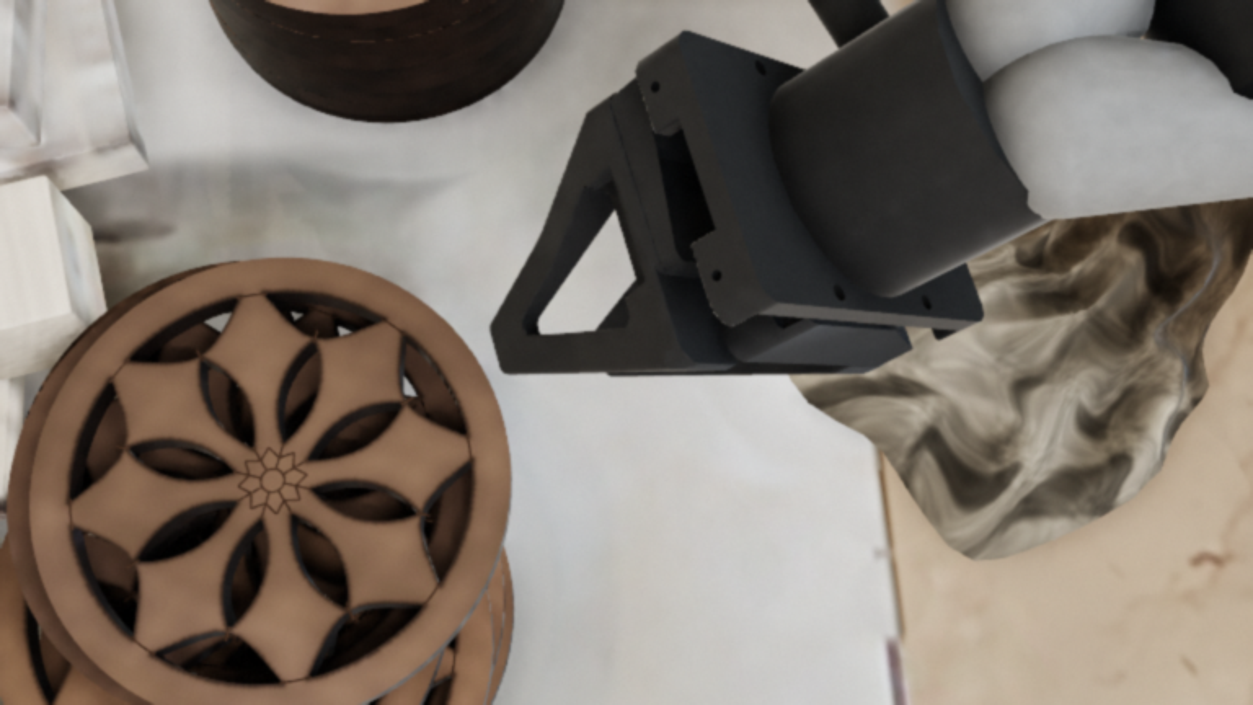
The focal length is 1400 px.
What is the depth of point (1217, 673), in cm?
46.9
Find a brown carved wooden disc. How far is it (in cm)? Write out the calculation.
Location: (420, 470)
Edges: (31, 481), (511, 481)
Span in pixels = 511 - 31 = 480 px
True span ~ 13.6 cm
Depth = focal length * true span / span in pixels = 1400 * 13.6 / 480 = 39.7 cm
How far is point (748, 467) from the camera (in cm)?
48.3
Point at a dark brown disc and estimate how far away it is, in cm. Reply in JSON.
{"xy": [283, 74], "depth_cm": 49.0}
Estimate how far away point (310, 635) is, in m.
0.39
